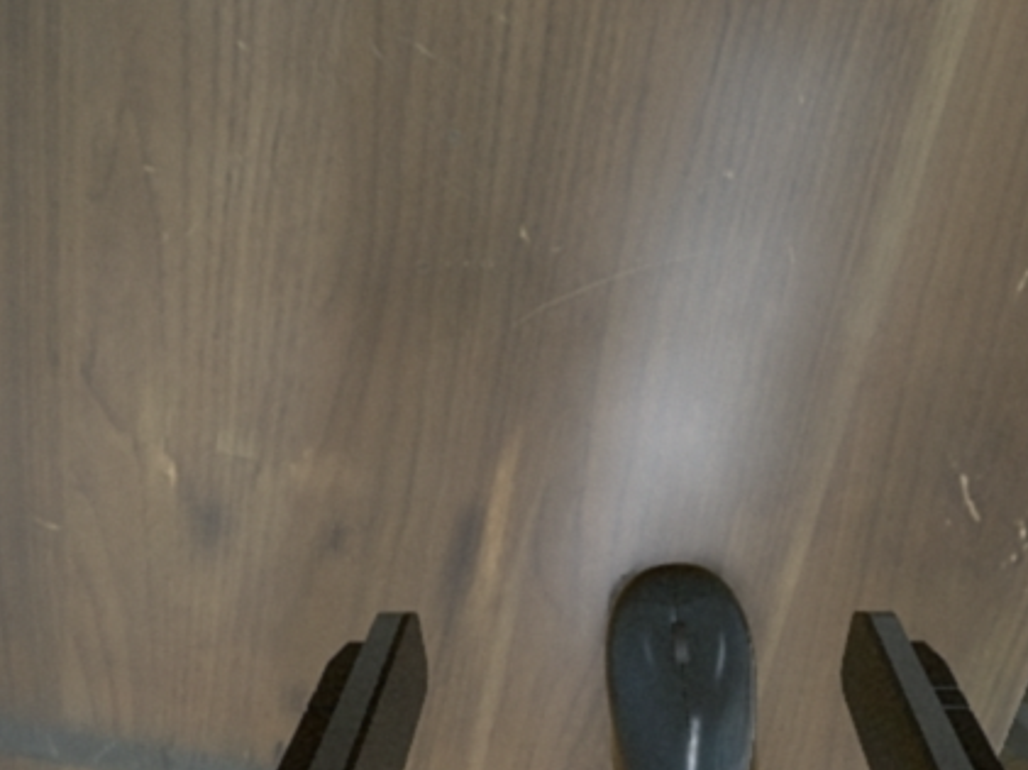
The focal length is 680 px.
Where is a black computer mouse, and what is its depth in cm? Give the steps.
Position in the image: (667, 746)
Endpoints: (611, 715), (756, 711)
Span in pixels = sqrt((756 - 611)^2 + (715 - 711)^2) = 145 px
Real span ≈ 5.4 cm
Distance = focal length * real span / span in pixels = 680 * 5.4 / 145 = 25.3 cm
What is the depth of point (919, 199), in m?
0.240
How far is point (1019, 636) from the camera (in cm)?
28.0
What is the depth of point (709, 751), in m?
0.242
